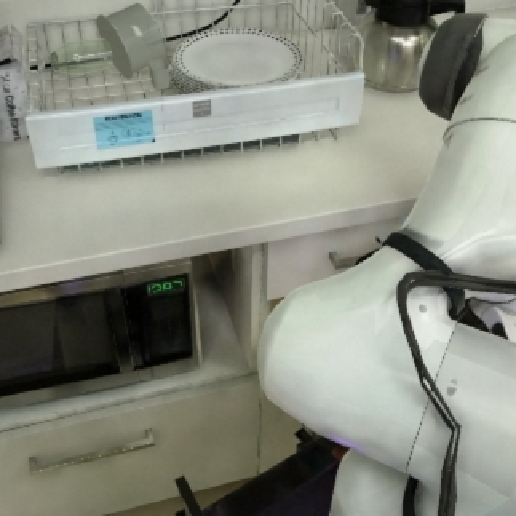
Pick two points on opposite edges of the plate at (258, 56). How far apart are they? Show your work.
Actual span ≈ 25.9 cm
Opposite edges: (174, 57), (303, 57)
Apparent span = 303 − 174 = 129 px
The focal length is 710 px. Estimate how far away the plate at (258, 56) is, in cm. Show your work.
Distance = focal length × actual span ÷ apparent span = 710 × 25.9 ÷ 129 = 142.6 cm
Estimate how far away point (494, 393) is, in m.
0.43
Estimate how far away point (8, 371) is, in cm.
124.8
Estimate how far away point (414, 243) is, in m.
0.49
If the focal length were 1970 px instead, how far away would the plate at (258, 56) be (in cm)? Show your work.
Distance = focal length × actual span ÷ apparent span = 1970 × 25.9 ÷ 129 = 395.5 cm
